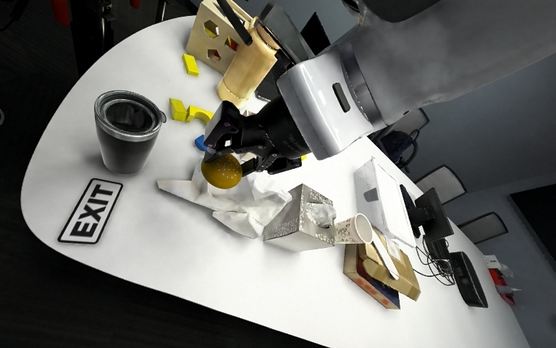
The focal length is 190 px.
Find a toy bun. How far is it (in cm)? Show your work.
Pixel: (227, 176)
Edge pixels: (202, 175), (241, 169)
Apparent span = sqrt((241 - 202)**2 + (175 - 169)**2) = 39 px
True span ~ 5.9 cm
Distance = focal length * true span / apparent span = 190 * 5.9 / 39 = 28.7 cm
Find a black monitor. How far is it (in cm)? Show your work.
Pixel: (426, 211)
Edge pixels: (418, 198), (436, 239)
Apparent span = sqrt((436 - 418)**2 + (239 - 198)**2) = 45 px
True span ~ 25.1 cm
Distance = focal length * true span / apparent span = 190 * 25.1 / 45 = 106.0 cm
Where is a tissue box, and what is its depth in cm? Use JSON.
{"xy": [298, 215], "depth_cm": 38.8}
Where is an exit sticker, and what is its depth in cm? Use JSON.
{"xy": [93, 209], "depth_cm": 28.9}
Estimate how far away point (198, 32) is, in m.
0.51
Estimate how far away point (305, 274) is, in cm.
49.3
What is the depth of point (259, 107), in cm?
66.4
